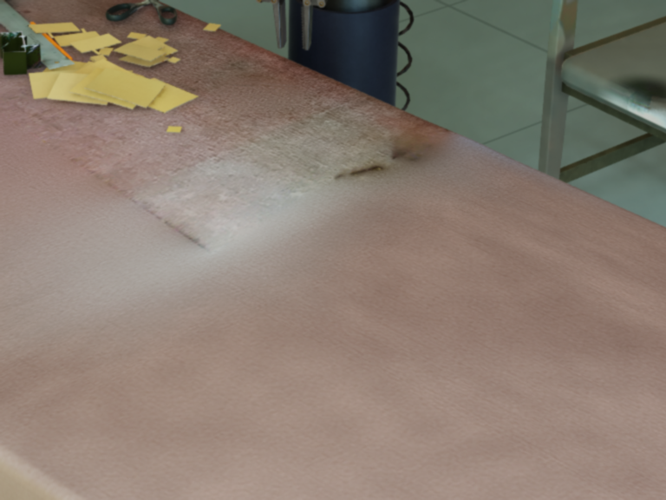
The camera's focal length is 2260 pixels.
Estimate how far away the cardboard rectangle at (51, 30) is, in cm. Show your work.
True size ≈ 6.8 cm
Edges: (33, 31), (78, 29)
Size in pixels = √((78 - 33)² + (31 - 29)²) = 45 px
Distance from the camera = focal length · true size / size in pixels = 2260 · 6.8 / 45 = 341.5 cm
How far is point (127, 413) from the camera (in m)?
2.44
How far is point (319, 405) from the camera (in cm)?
247.5
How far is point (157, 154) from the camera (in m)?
2.98
